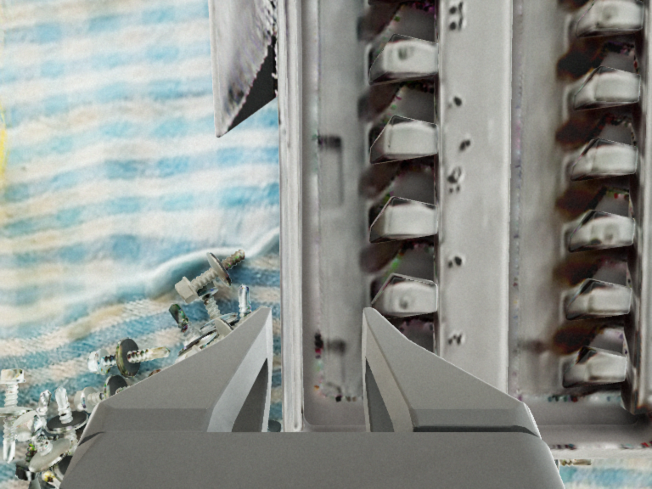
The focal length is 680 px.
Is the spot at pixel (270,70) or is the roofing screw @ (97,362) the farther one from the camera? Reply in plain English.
Between the spot at pixel (270,70) and the roofing screw @ (97,362), the more distant from the lens is the roofing screw @ (97,362).
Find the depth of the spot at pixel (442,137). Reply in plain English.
From the viewpoint of this photo, the spot at pixel (442,137) is 20.1 cm away.
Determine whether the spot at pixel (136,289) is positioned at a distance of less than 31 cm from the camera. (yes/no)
yes
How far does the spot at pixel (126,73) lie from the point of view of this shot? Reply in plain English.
From the lens, the spot at pixel (126,73) is about 23.0 cm away.
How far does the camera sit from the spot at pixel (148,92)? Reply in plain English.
The range from the camera to the spot at pixel (148,92) is 23.0 cm.
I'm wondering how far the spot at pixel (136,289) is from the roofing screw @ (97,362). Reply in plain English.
As the crow flies, the roofing screw @ (97,362) to the spot at pixel (136,289) is 2.7 cm.
